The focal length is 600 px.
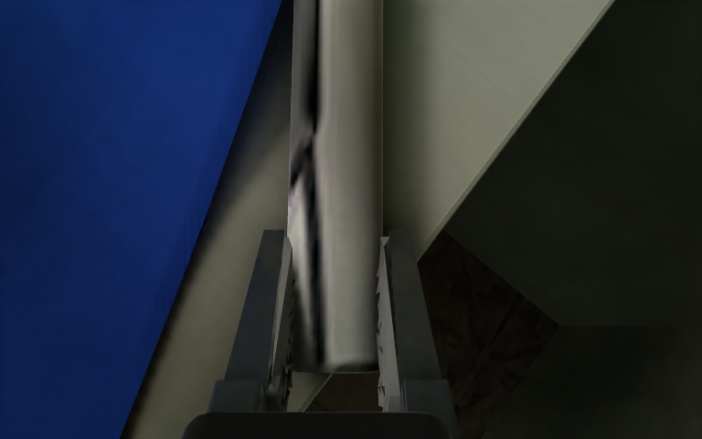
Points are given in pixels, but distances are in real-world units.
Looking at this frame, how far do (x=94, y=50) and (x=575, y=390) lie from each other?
76.7cm

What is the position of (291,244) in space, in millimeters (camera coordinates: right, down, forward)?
(-12, 5, 124)

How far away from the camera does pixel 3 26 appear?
0.133 meters

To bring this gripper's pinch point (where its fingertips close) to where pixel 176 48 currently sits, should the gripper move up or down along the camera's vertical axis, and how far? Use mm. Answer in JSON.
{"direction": "up", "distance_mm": 46}

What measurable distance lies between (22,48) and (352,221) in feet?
0.277

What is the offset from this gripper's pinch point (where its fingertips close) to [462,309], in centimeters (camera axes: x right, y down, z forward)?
(17.8, 13.3, 80.9)

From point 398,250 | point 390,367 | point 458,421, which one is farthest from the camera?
point 458,421

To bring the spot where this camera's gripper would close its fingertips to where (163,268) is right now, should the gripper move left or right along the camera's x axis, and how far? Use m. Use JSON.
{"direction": "left", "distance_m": 0.039}

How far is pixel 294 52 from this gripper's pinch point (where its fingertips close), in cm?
4.7

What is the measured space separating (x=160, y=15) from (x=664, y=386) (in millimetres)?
646

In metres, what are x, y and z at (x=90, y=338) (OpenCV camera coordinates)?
(-0.057, 0.026, 0.129)

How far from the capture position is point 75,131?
13.3 centimetres

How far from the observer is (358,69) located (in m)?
0.126

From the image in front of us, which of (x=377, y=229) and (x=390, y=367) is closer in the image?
(x=390, y=367)

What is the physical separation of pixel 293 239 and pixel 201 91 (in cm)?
3.9

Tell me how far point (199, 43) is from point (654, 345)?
0.697 metres

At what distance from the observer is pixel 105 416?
5.08 inches

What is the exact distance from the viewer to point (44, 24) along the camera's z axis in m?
0.134

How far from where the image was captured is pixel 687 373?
23.57 inches

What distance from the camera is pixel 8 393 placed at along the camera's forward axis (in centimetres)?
12.5

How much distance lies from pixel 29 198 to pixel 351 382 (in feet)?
2.670

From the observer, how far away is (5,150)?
0.131 m

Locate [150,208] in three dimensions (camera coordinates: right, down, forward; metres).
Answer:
(-0.045, -0.002, 0.132)

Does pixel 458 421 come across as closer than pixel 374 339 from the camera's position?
No

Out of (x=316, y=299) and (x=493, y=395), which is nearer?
(x=316, y=299)

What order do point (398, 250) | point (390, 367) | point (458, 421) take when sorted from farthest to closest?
point (458, 421) → point (398, 250) → point (390, 367)

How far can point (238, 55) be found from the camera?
0.428 feet
